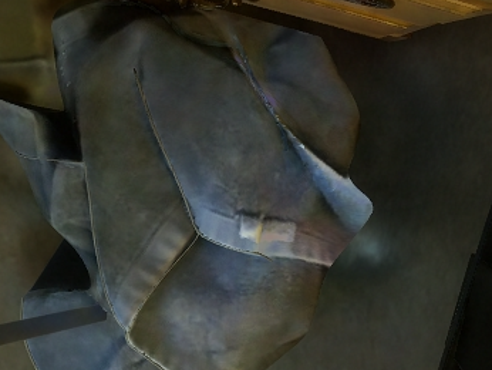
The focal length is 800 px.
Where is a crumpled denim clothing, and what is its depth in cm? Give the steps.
Position in the image: (201, 103)
Edges: (48, 221), (354, 154)
Span in pixels = sqrt((354 - 48)^2 + (221 - 154)^2) = 313 px
Actual span ≈ 26.4 cm
Depth = focal length * actual span / span in pixels = 800 * 26.4 / 313 = 67.5 cm
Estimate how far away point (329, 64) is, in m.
0.700
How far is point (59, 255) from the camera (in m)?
0.759
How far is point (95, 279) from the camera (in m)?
0.673
